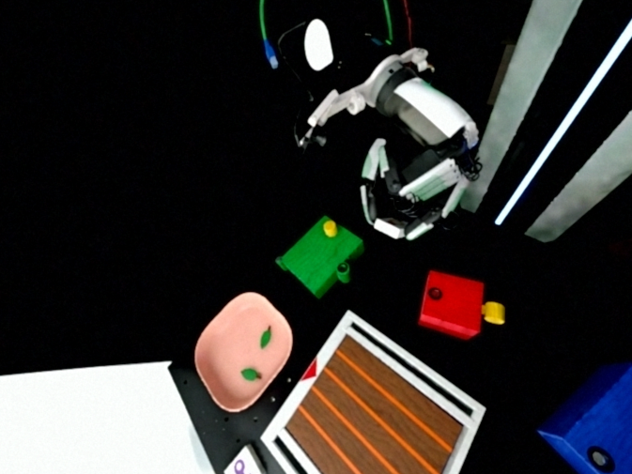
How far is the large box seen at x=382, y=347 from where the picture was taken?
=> Approximately 30.2 cm.
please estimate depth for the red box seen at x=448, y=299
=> Approximately 27.6 cm.
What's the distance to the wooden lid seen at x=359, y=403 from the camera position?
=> Approximately 25.5 cm.
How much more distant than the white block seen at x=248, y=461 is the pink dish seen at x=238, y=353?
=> Approximately 7.7 cm.
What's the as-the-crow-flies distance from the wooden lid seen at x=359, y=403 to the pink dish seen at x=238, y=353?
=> Approximately 19.2 cm.
